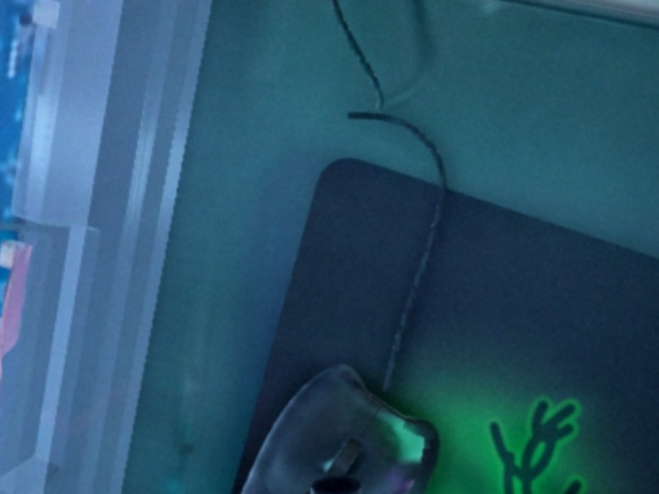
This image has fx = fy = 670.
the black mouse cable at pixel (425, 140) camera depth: 10 inches
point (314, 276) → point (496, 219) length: 3 inches
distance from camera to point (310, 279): 11 inches
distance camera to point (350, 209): 11 inches
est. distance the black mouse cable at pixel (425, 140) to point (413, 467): 5 inches
